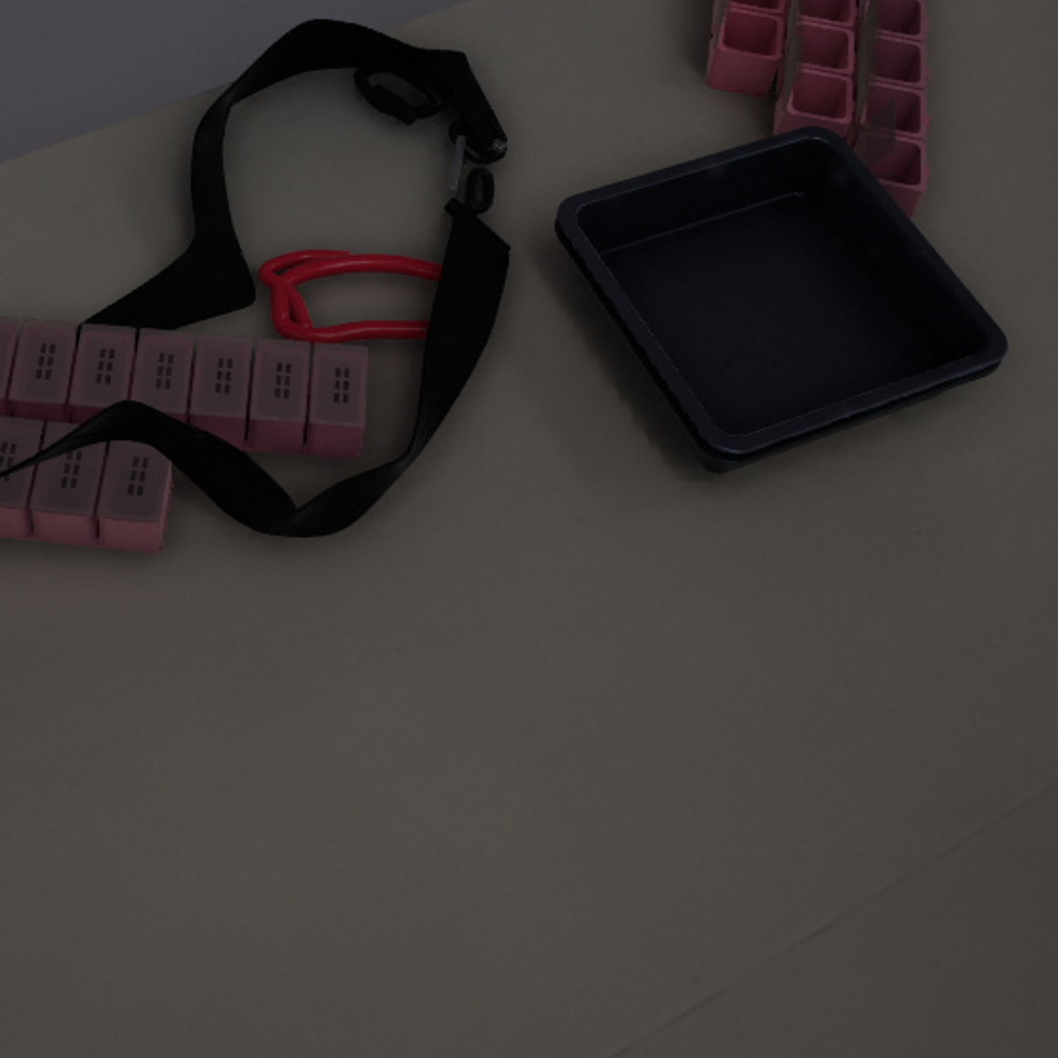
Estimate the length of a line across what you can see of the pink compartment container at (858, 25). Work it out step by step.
Real size ~ 8.5 cm
Edges: (711, 38), (926, 60)
Size in the image = sqrt((926 - 711)**2 + (60 - 38)**2) = 216 px
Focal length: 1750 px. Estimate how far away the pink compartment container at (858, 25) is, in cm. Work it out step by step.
Depth = focal length * real size / size in the image = 1750 * 8.5 / 216 = 68.9 cm
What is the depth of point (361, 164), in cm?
64.3
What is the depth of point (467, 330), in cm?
58.4
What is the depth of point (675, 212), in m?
0.619
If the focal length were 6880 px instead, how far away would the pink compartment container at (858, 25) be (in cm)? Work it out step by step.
Depth = focal length * real size / size in the image = 6880 * 8.5 / 216 = 270.7 cm
